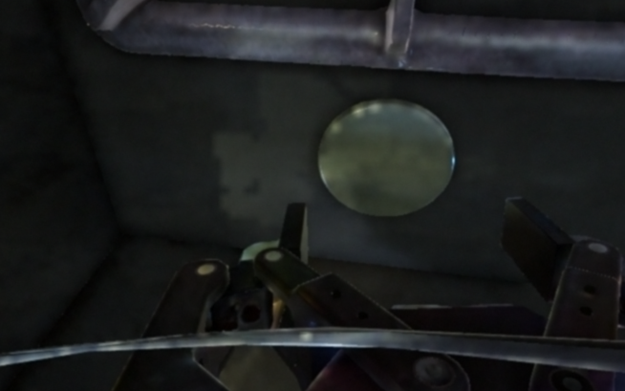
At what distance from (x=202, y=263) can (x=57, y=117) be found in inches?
5.27

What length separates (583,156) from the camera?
0.187m

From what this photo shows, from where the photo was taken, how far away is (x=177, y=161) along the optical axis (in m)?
0.224

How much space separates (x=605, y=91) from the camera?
0.167 metres

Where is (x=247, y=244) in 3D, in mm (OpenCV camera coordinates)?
(-39, 29, 257)

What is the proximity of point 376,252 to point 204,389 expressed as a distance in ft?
0.581

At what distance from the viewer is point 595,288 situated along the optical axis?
93mm

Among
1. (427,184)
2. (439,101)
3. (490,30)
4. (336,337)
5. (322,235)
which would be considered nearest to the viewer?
(336,337)

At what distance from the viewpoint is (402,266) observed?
0.249 metres

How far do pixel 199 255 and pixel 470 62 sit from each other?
0.606 ft

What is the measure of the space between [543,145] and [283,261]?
141 millimetres

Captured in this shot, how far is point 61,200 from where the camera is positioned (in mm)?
209

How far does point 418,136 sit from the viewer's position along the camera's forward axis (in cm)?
18.6

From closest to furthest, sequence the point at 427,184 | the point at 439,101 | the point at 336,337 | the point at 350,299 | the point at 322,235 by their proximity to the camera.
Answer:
the point at 336,337
the point at 350,299
the point at 439,101
the point at 427,184
the point at 322,235

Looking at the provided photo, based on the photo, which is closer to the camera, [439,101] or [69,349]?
[69,349]

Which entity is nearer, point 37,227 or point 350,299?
point 350,299

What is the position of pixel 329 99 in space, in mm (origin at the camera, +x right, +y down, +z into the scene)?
(8, -45, 188)

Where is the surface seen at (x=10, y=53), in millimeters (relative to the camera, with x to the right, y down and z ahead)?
(-122, -58, 168)

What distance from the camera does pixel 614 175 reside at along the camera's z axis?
19.0 cm

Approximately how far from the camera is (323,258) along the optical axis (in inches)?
10.01

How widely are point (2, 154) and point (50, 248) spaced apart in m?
0.055

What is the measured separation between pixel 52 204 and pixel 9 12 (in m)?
0.086

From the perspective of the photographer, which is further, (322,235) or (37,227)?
(322,235)
